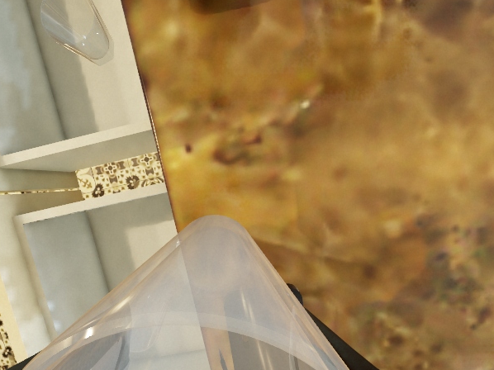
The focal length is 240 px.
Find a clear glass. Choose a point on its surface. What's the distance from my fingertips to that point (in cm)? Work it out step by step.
Where the fingertips would meet: pixel (207, 319), depth ~ 9.0 cm
Clear glass: pixel (72, 23), depth ~ 36.8 cm
Ahead = object depth - fingertip depth = 36.8 - 9.0 = 27.8 cm
Right of the fingertips ~ -21.8 cm
Down from the fingertips ~ -33.1 cm
Distance = sqrt(ahead**2 + right**2 + down**2) = sqrt(27.8**2 + (-21.8)**2 + (-33.1)**2) = 48.4 cm
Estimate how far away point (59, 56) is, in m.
0.42
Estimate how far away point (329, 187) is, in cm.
22.4
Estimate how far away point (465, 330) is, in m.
0.23
